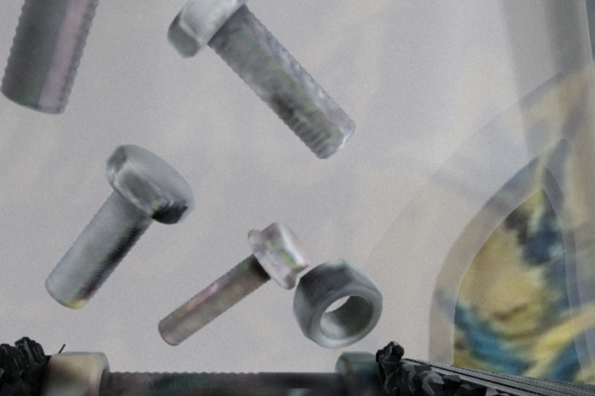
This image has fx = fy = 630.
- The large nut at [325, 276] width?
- roughly 1.7cm
